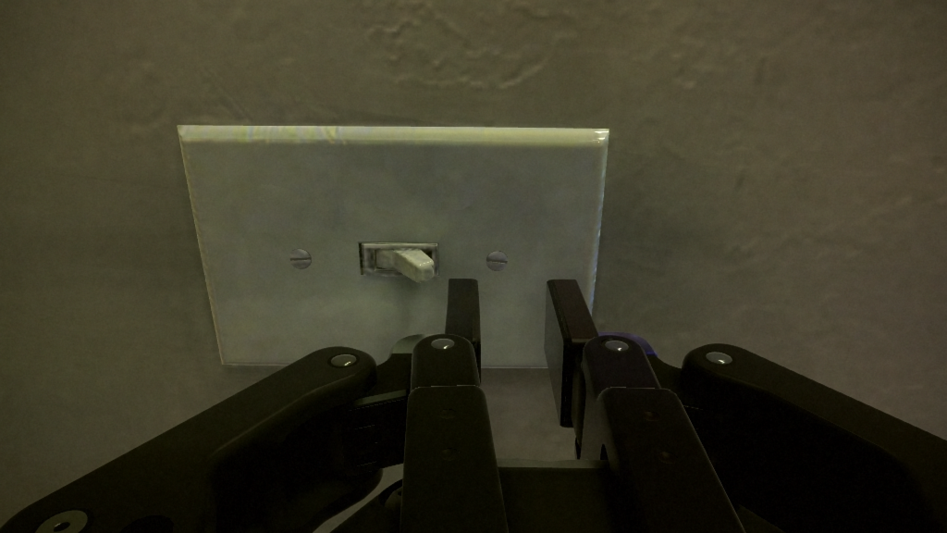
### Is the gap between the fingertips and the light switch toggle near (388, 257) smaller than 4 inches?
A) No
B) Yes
B)

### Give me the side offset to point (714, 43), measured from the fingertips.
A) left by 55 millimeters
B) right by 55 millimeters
B)

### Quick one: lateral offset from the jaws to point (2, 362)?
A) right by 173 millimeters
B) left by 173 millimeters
B)

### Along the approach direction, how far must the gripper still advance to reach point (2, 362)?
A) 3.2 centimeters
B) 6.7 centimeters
A)

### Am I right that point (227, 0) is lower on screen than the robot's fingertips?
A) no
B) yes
A)

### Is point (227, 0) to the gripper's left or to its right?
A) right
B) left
B)

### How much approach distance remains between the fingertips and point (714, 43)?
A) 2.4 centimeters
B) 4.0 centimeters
A)

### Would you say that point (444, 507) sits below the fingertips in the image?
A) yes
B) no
A)

